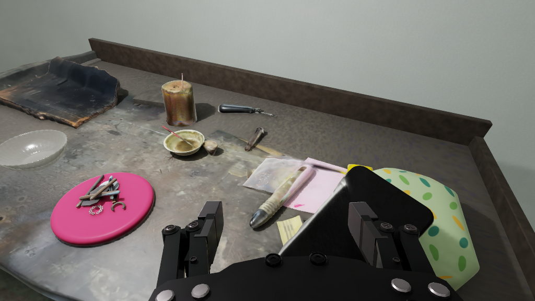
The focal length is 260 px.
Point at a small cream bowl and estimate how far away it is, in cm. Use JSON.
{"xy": [171, 143], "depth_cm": 46.7}
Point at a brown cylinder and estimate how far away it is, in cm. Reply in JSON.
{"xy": [178, 115], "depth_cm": 51.5}
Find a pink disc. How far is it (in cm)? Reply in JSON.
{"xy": [116, 221], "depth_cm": 33.3}
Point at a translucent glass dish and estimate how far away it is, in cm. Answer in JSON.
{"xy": [37, 147], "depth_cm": 43.7}
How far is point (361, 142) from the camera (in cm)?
52.7
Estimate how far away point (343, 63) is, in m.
0.904
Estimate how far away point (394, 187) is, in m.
0.244
